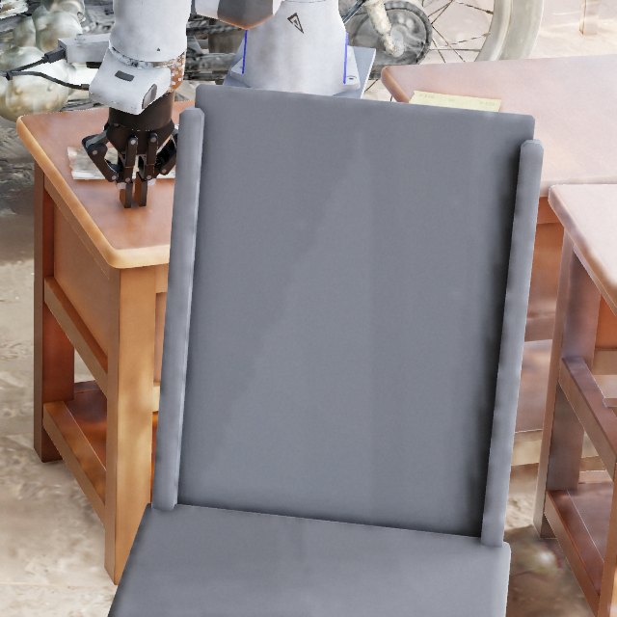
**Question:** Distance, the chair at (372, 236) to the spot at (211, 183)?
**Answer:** Roughly 0.17 m

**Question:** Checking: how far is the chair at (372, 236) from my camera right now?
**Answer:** Roughly 2.30 m

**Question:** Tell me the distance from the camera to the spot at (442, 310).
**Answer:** Roughly 2.31 m

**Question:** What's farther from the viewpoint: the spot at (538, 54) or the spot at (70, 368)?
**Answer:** The spot at (538, 54)

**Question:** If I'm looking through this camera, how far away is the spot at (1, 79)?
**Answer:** Roughly 3.65 m

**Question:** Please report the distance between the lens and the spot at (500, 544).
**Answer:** Roughly 2.33 m

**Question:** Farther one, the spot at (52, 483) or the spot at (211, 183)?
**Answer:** The spot at (52, 483)

